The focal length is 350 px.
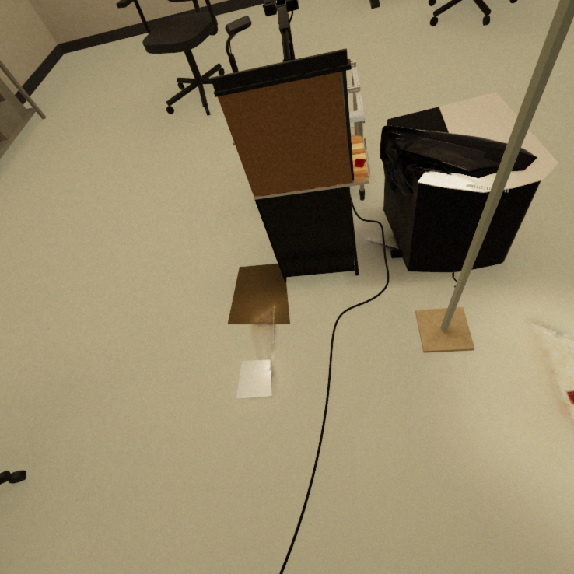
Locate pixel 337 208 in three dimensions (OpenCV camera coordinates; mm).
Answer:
(183, -282, 1252)

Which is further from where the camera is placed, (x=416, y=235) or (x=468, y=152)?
(x=416, y=235)

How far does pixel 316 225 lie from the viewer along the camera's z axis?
1.329 meters

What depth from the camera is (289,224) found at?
1.325 meters

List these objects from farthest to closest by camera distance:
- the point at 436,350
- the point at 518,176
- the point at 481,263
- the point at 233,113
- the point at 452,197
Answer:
the point at 481,263 → the point at 436,350 → the point at 452,197 → the point at 518,176 → the point at 233,113

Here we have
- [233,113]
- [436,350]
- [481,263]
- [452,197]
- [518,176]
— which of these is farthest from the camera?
[481,263]

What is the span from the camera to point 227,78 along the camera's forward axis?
0.890 metres

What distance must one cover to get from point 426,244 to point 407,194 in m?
0.224

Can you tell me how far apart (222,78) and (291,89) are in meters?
0.177

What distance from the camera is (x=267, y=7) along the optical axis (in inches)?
40.74

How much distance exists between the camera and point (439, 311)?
55.13 inches

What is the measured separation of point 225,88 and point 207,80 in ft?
7.116

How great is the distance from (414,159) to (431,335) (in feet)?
2.156

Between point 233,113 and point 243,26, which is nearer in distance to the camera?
point 233,113

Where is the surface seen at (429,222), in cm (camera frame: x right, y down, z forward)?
(53.0, -24.2, 129.8)

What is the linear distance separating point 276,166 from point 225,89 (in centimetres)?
27.0

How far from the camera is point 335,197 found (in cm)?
120.7

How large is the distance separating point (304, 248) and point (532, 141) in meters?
0.852

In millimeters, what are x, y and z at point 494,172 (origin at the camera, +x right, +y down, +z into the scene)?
(656, -364, 1109)

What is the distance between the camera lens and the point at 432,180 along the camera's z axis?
1151 mm

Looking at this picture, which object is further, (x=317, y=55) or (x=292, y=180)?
(x=292, y=180)

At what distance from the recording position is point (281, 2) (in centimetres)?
104.9

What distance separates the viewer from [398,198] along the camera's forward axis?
4.786 feet
